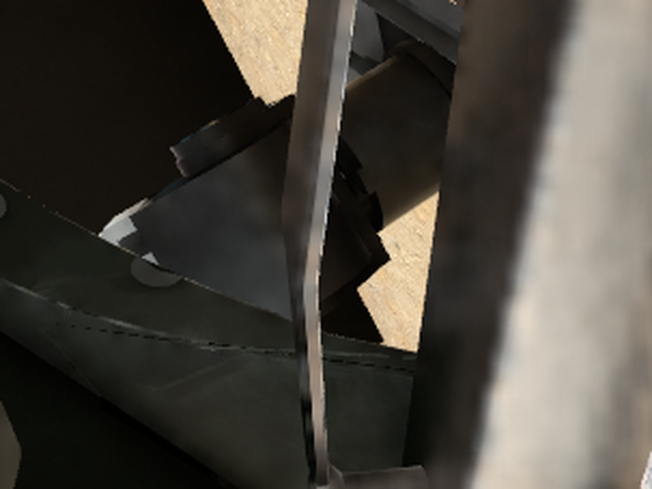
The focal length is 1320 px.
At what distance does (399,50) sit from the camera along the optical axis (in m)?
0.577

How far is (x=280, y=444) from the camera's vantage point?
0.847 ft

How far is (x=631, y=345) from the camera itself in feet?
0.539

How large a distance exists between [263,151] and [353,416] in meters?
0.281

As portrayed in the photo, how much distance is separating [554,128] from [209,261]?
0.390 meters

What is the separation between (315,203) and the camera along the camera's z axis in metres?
0.164

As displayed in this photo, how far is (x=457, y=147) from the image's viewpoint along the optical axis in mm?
178

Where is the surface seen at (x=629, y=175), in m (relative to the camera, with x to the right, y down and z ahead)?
(0.033, -0.007, 0.142)

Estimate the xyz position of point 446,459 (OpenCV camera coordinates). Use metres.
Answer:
(0.019, 0.033, 0.204)

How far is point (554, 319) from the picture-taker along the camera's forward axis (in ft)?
0.526

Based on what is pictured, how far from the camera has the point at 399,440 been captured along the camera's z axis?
245 mm

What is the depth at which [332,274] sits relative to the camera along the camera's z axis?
522 millimetres

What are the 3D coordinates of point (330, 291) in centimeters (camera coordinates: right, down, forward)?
(0.2, 1.8, 52.1)

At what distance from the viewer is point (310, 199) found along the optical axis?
16.4 centimetres
